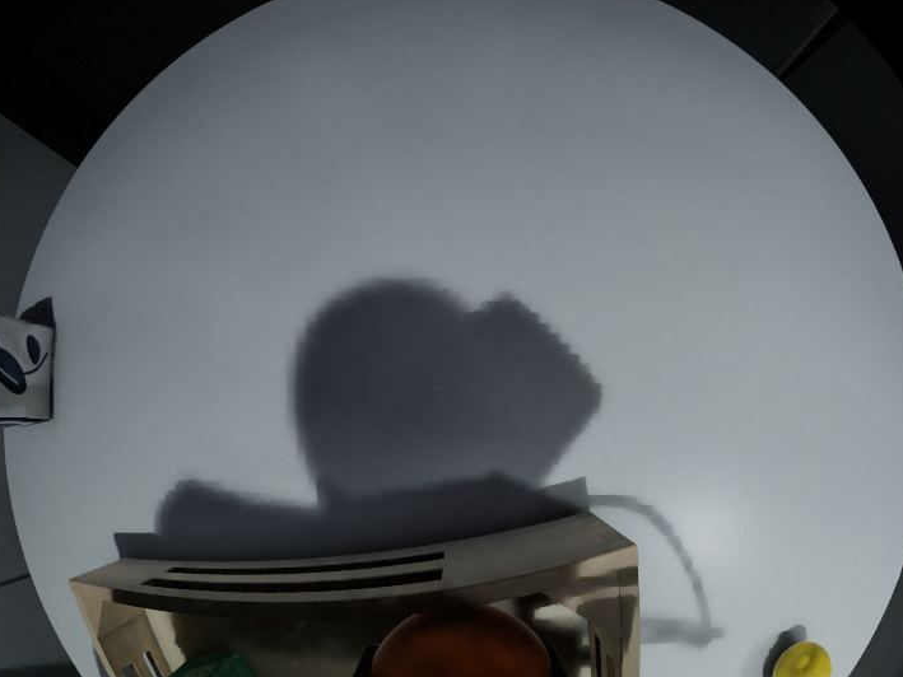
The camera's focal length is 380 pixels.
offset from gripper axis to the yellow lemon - Right 240 mm, then down 87 mm.
